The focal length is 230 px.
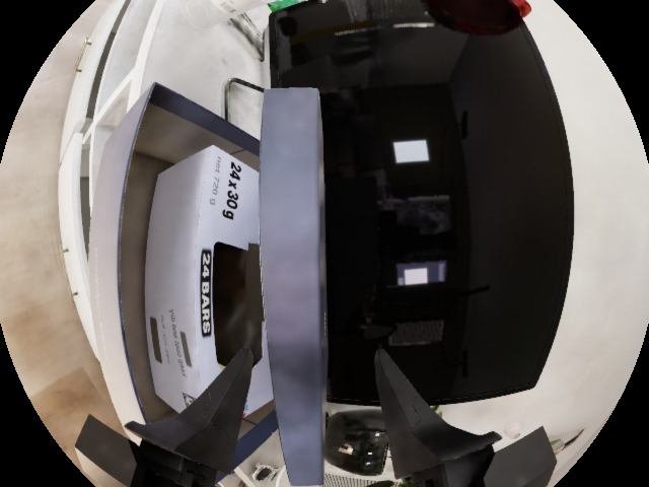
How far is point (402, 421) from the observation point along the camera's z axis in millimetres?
72

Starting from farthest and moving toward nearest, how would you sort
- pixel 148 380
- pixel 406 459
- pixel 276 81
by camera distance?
1. pixel 276 81
2. pixel 148 380
3. pixel 406 459

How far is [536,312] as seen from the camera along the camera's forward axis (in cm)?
30.3

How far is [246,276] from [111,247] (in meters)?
0.124

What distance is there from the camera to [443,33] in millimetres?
260

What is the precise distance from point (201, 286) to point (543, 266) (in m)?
0.517

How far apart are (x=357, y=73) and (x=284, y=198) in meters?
0.359

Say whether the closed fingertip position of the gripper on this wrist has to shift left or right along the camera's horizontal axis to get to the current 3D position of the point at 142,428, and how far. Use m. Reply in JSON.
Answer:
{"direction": "left", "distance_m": 0.060}

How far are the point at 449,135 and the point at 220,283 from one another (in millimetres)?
382

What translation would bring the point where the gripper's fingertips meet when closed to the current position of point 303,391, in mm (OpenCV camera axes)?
(-6, 27, 2)

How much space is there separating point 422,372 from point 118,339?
49.2cm

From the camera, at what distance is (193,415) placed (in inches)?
2.59

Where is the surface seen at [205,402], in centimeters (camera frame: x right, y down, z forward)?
(-5.2, 6.9, 7.4)

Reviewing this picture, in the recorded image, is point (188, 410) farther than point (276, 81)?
No

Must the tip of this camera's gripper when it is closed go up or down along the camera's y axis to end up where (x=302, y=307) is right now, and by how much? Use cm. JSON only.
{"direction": "up", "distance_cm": 2.9}

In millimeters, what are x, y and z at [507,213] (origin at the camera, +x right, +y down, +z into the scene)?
(309, -50, 300)

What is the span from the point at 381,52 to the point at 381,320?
49.3 centimetres

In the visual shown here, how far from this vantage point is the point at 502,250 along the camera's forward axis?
31.3 centimetres

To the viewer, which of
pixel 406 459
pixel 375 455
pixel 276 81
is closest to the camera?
pixel 406 459

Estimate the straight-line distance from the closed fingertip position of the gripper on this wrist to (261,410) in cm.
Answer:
19.3

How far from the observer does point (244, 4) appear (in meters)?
0.185

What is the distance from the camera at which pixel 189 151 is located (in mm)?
201

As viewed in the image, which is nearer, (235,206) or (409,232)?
(235,206)

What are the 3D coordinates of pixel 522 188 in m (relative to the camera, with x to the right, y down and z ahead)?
(0.339, -0.095, 0.283)

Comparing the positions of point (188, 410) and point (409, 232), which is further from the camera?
point (409, 232)

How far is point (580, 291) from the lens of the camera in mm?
417

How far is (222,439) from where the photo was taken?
0.070 m
